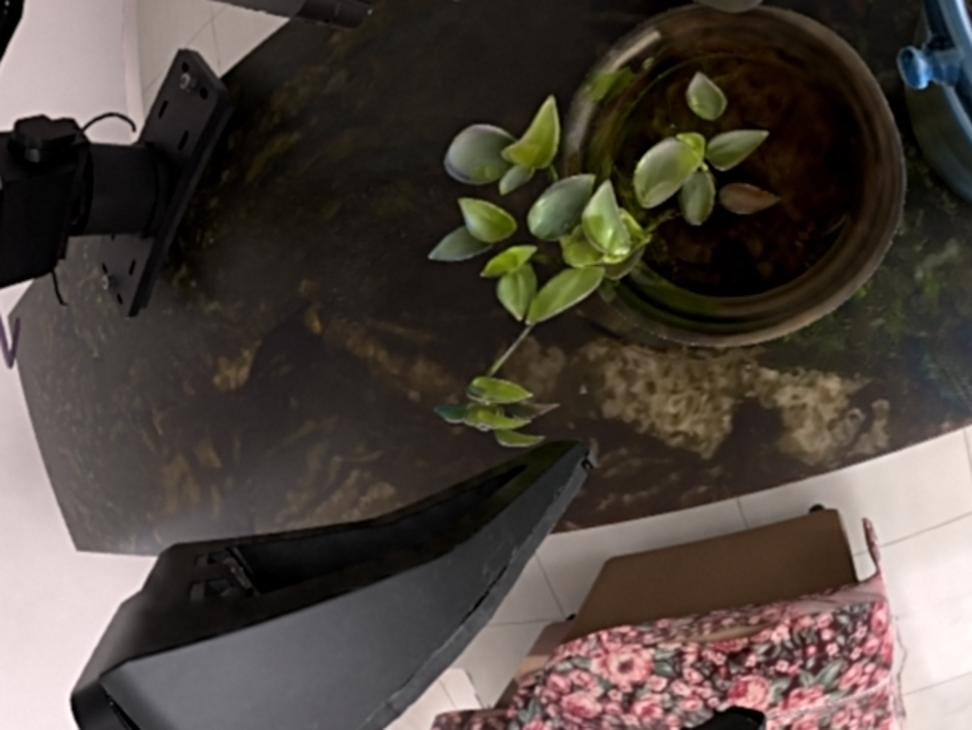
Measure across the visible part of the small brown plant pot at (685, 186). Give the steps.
Physical span ~ 9.7 cm
Edge pixels: (584, 78), (699, 344)
Span in pixels = sqrt((699 - 584)**2 + (344 - 78)**2) = 290 px
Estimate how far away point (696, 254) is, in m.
0.216
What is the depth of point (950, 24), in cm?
10.3
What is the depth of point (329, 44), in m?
0.304
